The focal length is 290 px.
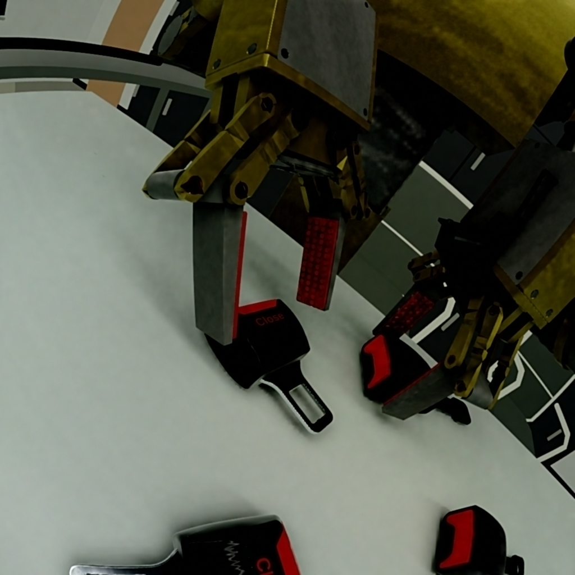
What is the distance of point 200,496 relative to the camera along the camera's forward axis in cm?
10.0

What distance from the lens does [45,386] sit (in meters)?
0.09

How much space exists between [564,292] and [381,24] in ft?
1.22

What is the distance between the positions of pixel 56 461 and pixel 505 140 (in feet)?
1.54

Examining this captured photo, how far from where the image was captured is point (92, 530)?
2.54 inches

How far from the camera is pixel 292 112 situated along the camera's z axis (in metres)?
0.10

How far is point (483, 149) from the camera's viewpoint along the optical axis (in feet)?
1.19

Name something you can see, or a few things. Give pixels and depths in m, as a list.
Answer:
- black seat belt extender (273, 354): 0.152 m

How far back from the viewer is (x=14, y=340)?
9.6cm

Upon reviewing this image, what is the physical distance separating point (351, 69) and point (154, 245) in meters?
0.18

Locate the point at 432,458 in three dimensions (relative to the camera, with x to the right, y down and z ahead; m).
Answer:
(0.118, 0.139, 0.185)

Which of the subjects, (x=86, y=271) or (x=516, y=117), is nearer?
(x=86, y=271)

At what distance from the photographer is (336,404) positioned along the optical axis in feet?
0.60

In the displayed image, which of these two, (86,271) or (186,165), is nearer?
(186,165)

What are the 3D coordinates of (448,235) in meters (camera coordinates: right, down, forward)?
(0.091, -0.029, 0.143)

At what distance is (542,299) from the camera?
110mm

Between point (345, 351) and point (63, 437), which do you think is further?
point (345, 351)

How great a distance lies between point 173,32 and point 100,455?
0.47 metres
